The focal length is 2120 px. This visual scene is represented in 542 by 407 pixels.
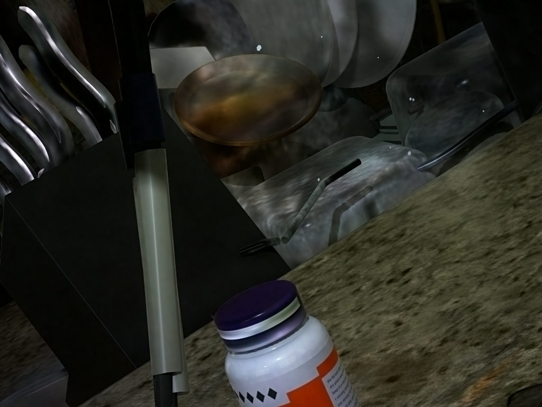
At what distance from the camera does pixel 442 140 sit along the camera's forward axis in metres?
1.565

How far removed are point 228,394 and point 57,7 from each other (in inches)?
62.48

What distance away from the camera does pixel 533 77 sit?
1.479 metres

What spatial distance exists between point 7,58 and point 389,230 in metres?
0.287

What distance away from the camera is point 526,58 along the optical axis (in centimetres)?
147.4

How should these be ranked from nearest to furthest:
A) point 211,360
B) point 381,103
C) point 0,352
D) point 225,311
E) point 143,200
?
point 143,200 → point 225,311 → point 211,360 → point 0,352 → point 381,103

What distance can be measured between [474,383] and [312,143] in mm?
874

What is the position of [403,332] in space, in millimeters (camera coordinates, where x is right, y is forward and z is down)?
(72, 1151, 70)

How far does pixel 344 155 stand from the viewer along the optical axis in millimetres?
1598

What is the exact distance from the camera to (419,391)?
3.497 feet

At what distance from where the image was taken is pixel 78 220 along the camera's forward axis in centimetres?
137.7

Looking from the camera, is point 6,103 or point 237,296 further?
point 6,103

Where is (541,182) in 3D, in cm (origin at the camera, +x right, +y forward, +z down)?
(16.4, 128.9, -1.3)

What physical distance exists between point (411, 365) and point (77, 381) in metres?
0.401

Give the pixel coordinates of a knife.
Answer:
[35,100]

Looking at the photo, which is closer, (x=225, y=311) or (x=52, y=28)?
(x=225, y=311)

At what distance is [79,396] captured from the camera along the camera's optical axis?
4.785 ft

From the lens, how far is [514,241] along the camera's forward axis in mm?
1211
